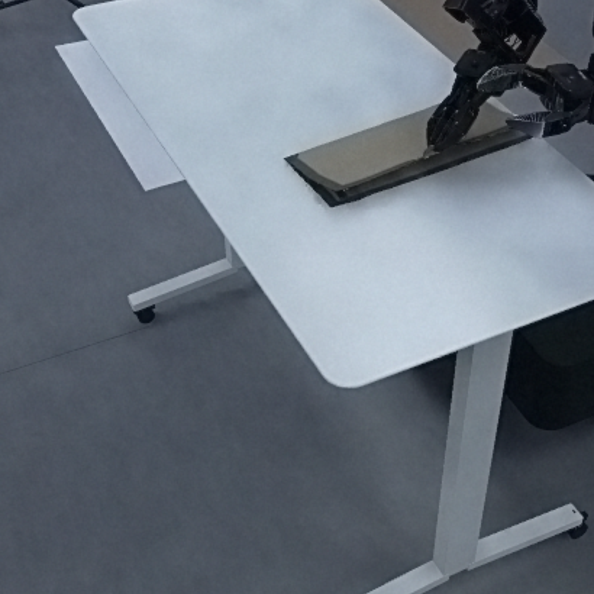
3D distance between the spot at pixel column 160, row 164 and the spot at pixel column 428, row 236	1.69 meters
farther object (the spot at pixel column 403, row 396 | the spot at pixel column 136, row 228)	The spot at pixel column 136, row 228
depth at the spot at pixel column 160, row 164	3.12 meters
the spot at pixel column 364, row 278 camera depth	1.50 meters
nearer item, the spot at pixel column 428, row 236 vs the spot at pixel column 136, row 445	The spot at pixel column 428, row 236
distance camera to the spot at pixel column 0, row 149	3.19 meters
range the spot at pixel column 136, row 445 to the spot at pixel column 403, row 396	0.62 meters
